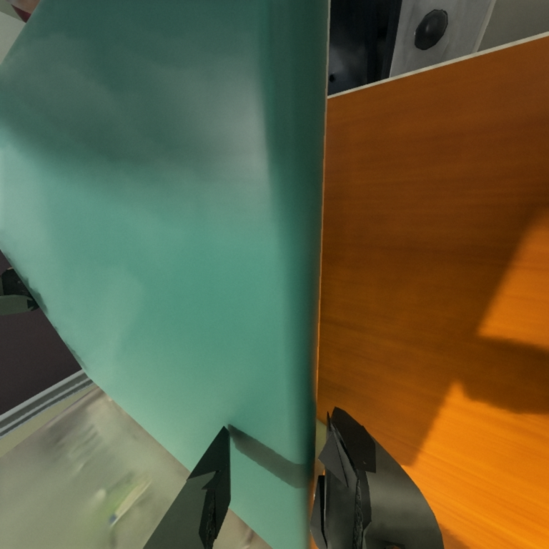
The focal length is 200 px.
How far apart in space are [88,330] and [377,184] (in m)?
0.27

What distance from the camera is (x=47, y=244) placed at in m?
0.13

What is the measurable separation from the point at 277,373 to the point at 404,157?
0.556 ft

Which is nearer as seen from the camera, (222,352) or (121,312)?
(222,352)

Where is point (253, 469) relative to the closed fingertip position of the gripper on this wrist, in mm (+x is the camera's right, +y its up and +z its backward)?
(-11, -19, -5)

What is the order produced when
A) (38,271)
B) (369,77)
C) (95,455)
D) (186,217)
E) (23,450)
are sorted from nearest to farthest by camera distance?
1. (186,217)
2. (38,271)
3. (95,455)
4. (23,450)
5. (369,77)

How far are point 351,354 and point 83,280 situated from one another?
24.4cm

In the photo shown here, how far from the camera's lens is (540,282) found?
0.13 meters

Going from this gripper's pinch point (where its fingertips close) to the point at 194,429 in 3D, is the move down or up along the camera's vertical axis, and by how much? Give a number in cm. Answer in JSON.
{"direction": "down", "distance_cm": 1.9}

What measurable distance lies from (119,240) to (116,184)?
0.075 feet

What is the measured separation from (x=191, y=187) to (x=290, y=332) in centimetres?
4.3

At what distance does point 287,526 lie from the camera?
117mm

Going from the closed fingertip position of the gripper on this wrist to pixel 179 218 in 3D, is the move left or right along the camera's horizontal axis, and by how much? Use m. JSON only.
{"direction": "left", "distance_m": 0.025}

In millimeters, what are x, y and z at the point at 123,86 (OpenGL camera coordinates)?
(-34, 42, -44)

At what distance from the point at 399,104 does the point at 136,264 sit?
0.19 m

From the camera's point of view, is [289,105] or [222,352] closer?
[289,105]

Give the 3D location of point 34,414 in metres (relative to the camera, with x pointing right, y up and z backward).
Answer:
(-1.137, -0.663, -0.936)

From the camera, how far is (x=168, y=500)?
0.21 metres

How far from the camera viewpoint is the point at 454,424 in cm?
19.3

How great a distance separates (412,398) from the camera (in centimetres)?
20.6

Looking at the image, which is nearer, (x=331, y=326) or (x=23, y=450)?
(x=331, y=326)

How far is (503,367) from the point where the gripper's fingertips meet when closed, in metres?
0.19

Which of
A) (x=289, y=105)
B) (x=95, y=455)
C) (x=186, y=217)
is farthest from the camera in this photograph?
(x=95, y=455)

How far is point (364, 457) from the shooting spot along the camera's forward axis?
2.50 inches

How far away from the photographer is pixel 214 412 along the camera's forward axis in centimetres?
10.0

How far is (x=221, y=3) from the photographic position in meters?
0.03

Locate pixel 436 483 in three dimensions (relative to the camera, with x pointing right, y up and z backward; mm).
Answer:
(187, -242, -228)
